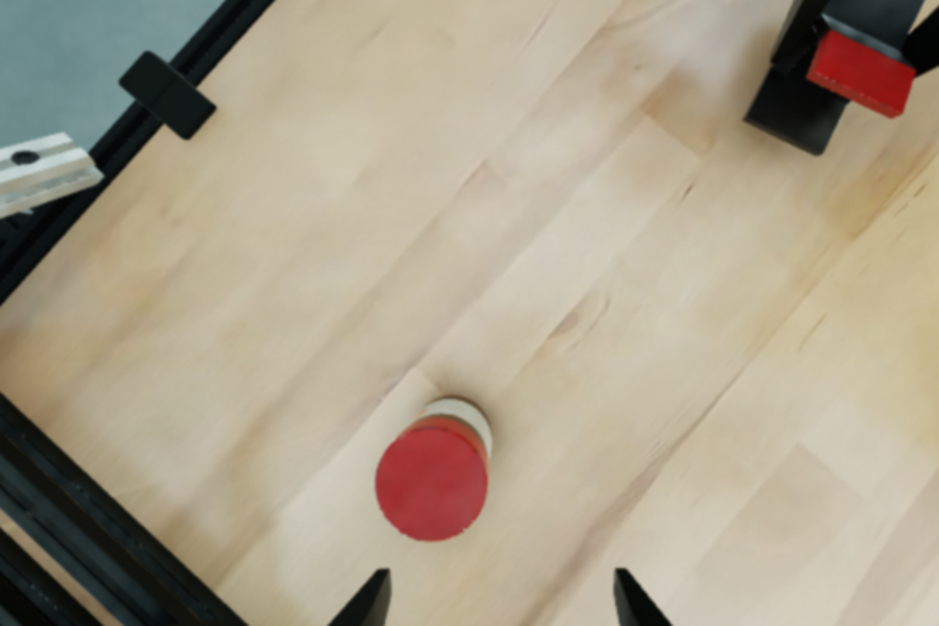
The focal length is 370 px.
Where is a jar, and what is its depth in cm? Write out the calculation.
Position in the image: (454, 451)
Opposite edges: (378, 463), (488, 472)
Span in the image = √((488 − 378)² + (472 − 463)²) = 110 px
True span ≈ 4.5 cm
Depth = focal length × true span / span in the image = 370 × 4.5 / 110 = 15.1 cm
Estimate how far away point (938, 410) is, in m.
0.198
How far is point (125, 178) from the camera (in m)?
0.207
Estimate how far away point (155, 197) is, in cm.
20.6
